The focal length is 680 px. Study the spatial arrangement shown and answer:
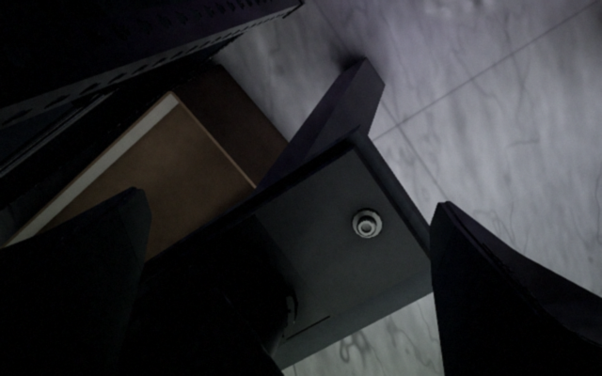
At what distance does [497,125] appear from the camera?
1036 mm

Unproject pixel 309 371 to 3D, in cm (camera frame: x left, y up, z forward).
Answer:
(-1.6, -33.9, 124.6)

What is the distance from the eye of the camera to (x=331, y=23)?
1.030m

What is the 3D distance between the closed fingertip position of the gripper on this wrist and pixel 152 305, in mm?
131

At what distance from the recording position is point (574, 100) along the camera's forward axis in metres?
1.003

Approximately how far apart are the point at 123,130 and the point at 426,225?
881 millimetres

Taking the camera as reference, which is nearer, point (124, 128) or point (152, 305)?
point (152, 305)

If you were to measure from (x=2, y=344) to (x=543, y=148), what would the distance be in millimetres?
1034

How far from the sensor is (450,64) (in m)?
1.018

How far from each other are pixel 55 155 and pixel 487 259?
1083 mm

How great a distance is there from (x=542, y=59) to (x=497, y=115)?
10.2 cm

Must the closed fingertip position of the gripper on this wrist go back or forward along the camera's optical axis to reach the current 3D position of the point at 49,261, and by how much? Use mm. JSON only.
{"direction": "back", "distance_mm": 46}

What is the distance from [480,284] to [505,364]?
0.054 feet

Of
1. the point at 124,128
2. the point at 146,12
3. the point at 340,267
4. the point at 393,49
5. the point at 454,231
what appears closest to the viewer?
the point at 454,231

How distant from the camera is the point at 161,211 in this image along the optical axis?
118.4cm

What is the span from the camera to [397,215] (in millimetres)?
343

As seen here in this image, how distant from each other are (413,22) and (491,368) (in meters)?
0.953

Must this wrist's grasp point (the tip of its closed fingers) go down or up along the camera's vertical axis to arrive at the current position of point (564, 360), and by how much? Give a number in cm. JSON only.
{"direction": "down", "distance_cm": 2.0}

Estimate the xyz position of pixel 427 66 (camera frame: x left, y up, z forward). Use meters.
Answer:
(-0.192, 0.185, 1.025)

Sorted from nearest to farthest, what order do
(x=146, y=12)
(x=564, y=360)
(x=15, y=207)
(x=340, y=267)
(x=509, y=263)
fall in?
(x=564, y=360) < (x=509, y=263) < (x=340, y=267) < (x=146, y=12) < (x=15, y=207)

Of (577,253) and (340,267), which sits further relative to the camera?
(577,253)

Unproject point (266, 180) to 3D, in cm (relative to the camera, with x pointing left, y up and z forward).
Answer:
(2.8, 0.7, 55.6)

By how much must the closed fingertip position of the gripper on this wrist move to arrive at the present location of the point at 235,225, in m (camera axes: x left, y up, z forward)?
(0.032, -0.020, 0.215)

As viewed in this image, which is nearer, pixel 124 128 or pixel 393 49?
pixel 393 49

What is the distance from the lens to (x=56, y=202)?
1.018 metres

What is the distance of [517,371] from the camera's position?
0.309 feet

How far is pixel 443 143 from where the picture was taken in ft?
3.477
